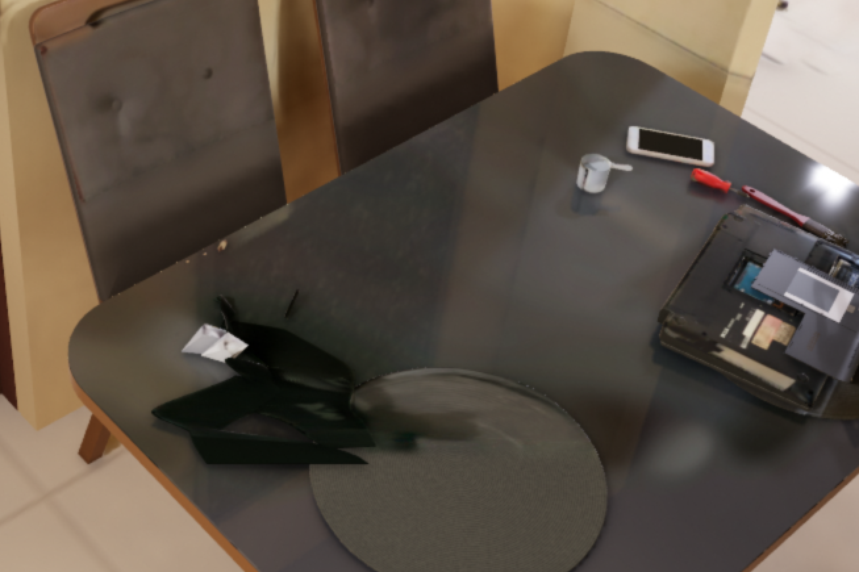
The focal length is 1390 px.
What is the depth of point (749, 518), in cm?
177.0
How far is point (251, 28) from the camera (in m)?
2.395
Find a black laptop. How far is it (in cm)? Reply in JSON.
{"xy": [746, 321], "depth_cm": 199.7}
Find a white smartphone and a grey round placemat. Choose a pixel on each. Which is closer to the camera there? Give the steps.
White smartphone: pixel (654, 145), depth ≈ 236.1 cm
Grey round placemat: pixel (505, 495), depth ≈ 176.8 cm
Compare the depths: 176.8 < 236.1
Closer: grey round placemat
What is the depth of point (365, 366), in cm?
192.9
